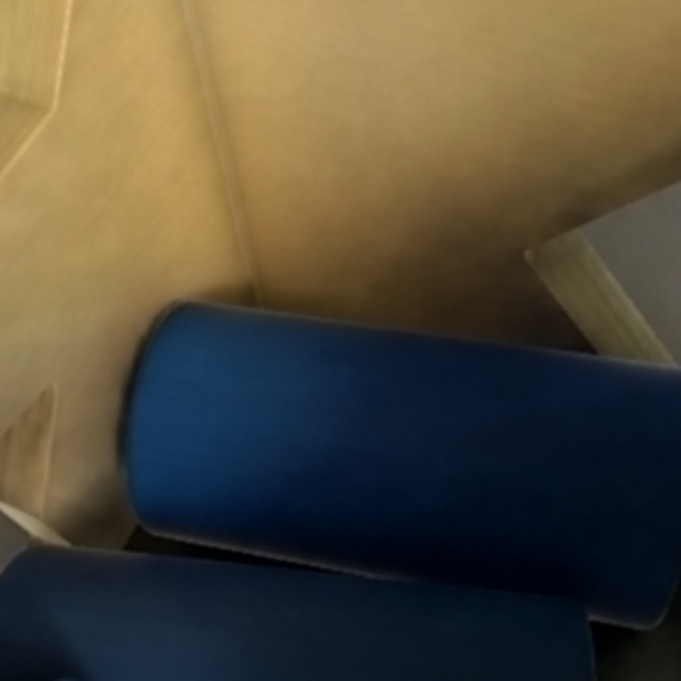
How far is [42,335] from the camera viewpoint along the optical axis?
0.096m

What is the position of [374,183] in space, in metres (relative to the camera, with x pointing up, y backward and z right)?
(0.017, -0.112, 0.004)

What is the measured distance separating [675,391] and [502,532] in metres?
0.023

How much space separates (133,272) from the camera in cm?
10.9

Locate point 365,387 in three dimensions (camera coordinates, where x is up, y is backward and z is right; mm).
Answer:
(-5, -105, 3)

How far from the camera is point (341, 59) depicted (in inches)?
3.92

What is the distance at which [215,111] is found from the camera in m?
0.114

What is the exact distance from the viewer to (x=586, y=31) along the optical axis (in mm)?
85

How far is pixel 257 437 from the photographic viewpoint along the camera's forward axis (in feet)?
0.342

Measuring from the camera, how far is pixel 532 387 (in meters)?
0.103

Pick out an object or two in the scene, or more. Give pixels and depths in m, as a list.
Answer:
- blue block (313, 489): 0.103 m

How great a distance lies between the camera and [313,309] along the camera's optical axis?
0.455ft
